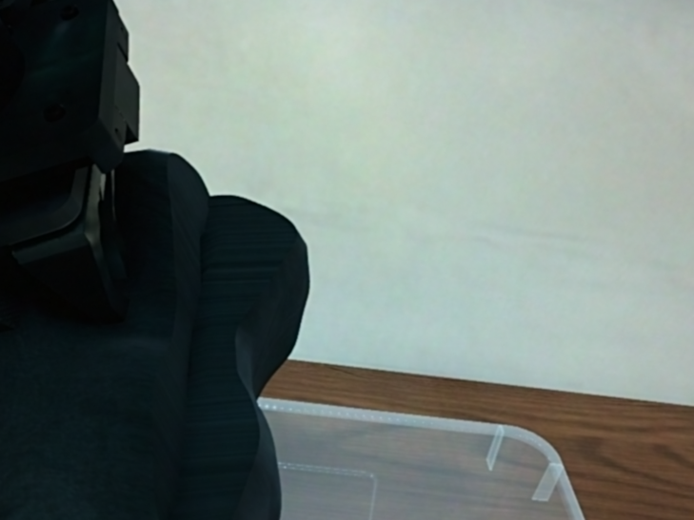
Checking the spot at pixel (28,284) against the spot at pixel (684,218), the one with less depth is the spot at pixel (28,284).
Checking the spot at pixel (178,168) against the spot at pixel (528,240), the one with less depth is the spot at pixel (178,168).
Checking the spot at pixel (415,98) against the spot at pixel (235,242), the one with less depth is the spot at pixel (235,242).
A straight line from the spot at pixel (28,284) to the spot at pixel (235,242) would be 87 mm long.
In this image, the depth of the spot at pixel (407,14) is roughly 627 mm.
